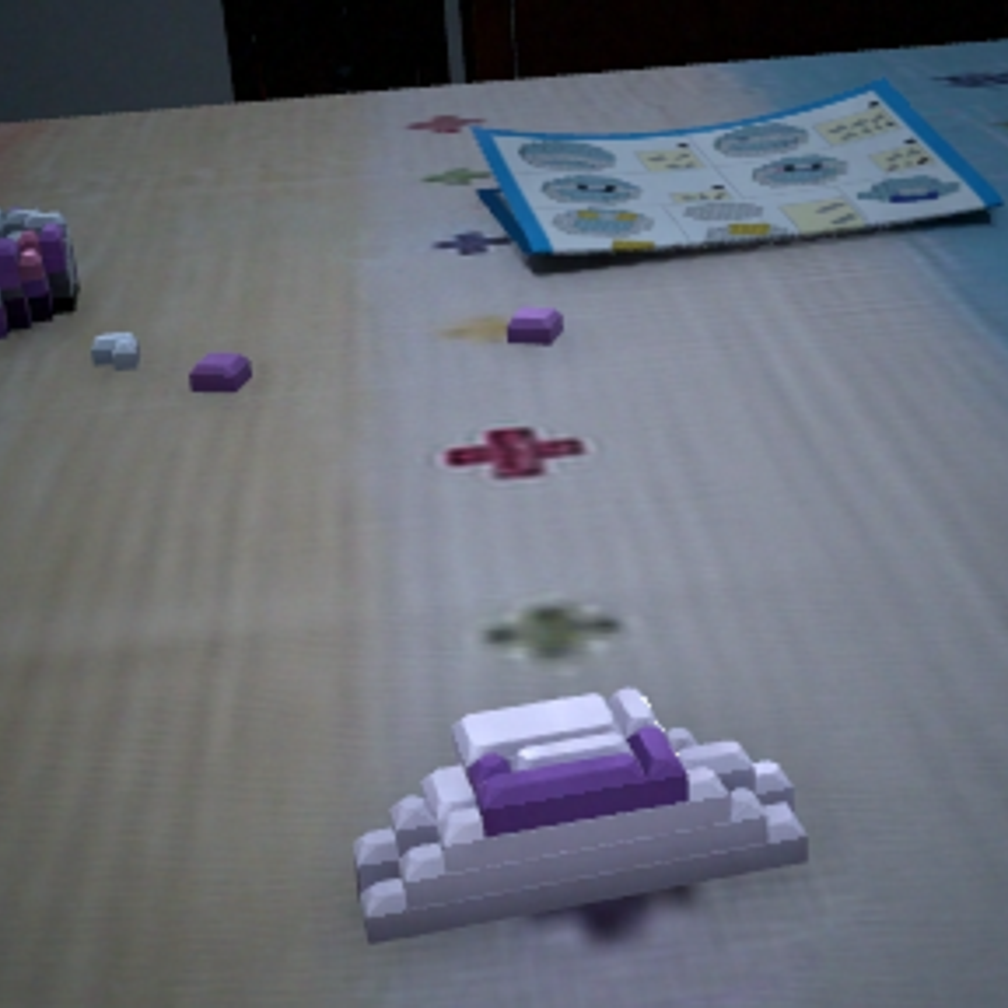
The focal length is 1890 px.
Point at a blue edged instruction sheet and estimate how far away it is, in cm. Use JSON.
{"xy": [582, 211], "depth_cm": 39.2}
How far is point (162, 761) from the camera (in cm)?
21.3
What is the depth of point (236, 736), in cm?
21.8
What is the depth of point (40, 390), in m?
0.331
